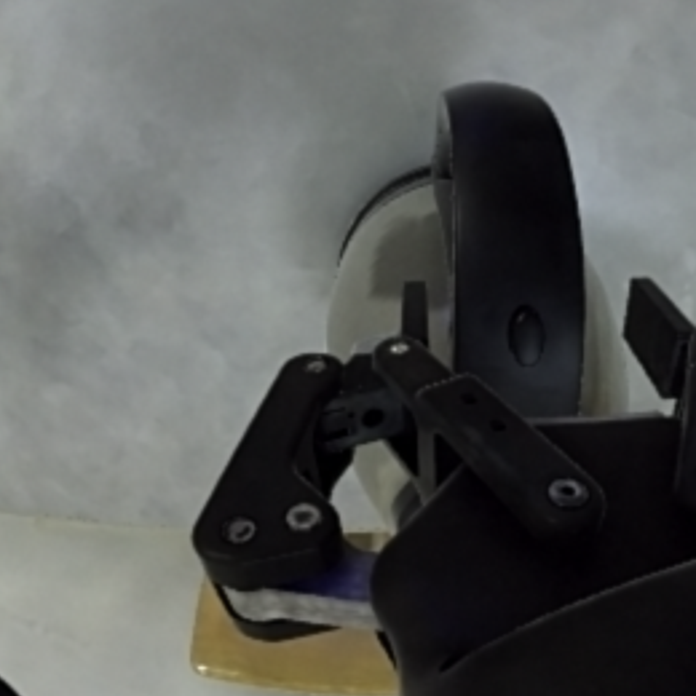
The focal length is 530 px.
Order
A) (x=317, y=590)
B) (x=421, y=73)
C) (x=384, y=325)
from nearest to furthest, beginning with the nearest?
1. (x=317, y=590)
2. (x=384, y=325)
3. (x=421, y=73)

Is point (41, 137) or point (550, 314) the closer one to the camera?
point (550, 314)

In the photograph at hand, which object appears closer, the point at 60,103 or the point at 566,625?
the point at 566,625

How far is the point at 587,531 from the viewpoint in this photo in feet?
0.218

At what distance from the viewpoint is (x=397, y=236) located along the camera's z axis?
0.794 ft

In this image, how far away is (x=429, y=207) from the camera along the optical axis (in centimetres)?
25.1

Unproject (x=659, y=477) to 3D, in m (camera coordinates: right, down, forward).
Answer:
(0.052, 0.023, 0.078)

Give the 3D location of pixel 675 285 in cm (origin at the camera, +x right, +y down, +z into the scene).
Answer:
(24.7, -4.7, 34.8)

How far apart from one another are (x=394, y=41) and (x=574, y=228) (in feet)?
0.734

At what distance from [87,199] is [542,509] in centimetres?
38.7

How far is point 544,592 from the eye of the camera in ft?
0.209

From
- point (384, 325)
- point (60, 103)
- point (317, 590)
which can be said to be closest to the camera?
point (317, 590)

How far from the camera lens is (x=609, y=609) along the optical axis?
3.9 centimetres

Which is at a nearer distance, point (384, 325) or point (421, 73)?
point (384, 325)

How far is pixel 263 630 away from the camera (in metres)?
0.083

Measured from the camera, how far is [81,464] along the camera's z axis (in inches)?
19.90

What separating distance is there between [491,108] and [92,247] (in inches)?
13.35

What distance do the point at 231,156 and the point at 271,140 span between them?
0.098 feet

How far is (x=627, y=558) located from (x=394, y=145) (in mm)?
301

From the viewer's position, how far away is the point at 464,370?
14.3 centimetres

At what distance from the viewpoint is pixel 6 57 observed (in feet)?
0.987

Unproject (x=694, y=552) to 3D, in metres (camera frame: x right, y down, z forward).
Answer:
(0.050, 0.031, 0.063)

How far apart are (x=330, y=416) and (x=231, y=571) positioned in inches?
1.92
